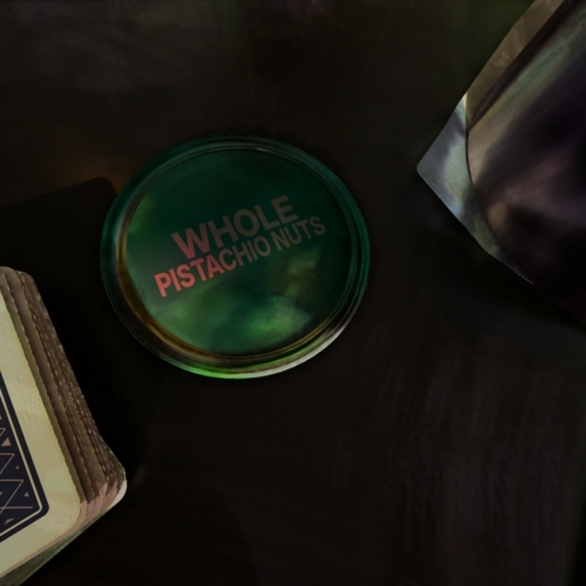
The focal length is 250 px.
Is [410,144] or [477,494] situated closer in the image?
[477,494]

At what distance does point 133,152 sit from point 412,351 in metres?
0.124

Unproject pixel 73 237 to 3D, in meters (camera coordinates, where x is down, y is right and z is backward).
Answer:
(-0.018, -0.072, -0.082)

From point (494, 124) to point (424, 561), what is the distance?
15.1 cm

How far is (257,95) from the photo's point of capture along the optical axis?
4.22 inches

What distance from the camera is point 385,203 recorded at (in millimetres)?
101

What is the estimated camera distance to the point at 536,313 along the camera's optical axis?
97 mm

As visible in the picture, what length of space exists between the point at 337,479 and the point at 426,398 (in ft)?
0.126

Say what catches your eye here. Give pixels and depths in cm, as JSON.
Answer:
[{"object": "green round lid", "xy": [228, 261], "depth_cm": 8.1}]

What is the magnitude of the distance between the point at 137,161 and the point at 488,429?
154mm

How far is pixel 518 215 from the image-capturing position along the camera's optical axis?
0.091m

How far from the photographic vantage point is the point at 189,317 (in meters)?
0.076

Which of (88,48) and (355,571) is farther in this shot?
(88,48)

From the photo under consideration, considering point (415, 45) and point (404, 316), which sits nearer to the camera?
point (404, 316)

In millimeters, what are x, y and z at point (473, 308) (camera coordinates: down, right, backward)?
(6, 68, -94)

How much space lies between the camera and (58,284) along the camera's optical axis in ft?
0.254

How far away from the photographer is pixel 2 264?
0.252 feet

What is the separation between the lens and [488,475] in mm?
80
